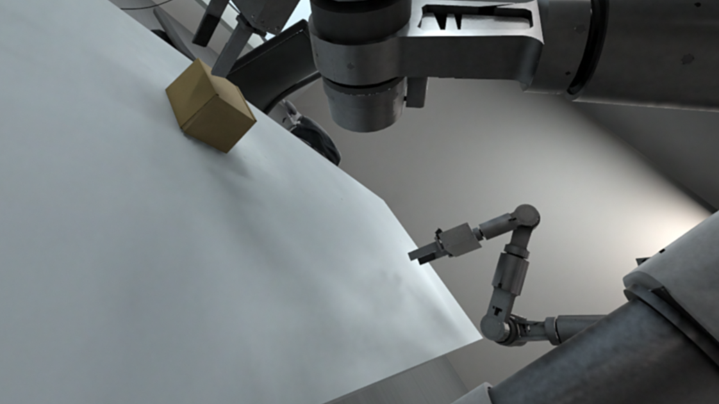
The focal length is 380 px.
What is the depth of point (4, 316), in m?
0.23
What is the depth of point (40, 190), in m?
0.31
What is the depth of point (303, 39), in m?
1.40
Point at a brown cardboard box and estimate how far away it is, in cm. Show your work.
Pixel: (219, 100)
Edges: (176, 77), (241, 138)
Apparent size = sqrt((241 - 176)**2 + (138 - 77)**2) = 89 px
True size ~ 14.7 cm
Depth = focal length * true size / apparent size = 380 * 14.7 / 89 = 62.8 cm
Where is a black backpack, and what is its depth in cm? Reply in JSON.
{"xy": [310, 132], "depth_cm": 207.3}
